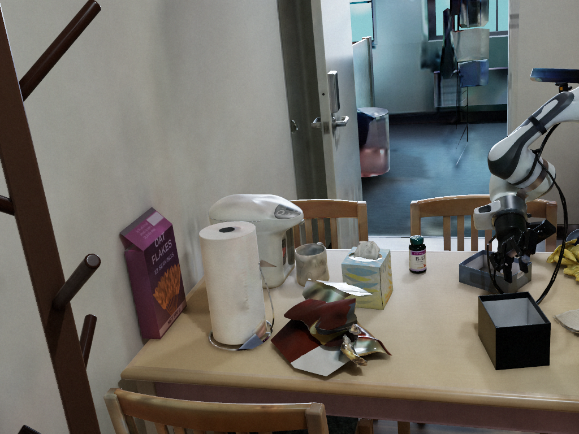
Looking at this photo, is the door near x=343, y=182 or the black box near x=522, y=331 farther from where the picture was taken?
The door

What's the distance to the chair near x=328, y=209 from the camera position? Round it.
About 2.4 m

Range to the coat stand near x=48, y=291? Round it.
About 0.9 m

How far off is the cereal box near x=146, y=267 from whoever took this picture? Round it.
About 1.7 m

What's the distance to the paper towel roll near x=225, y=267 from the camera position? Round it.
About 1.6 m

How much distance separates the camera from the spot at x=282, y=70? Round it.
About 3.1 m

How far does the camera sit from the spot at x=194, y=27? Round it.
About 2.1 m

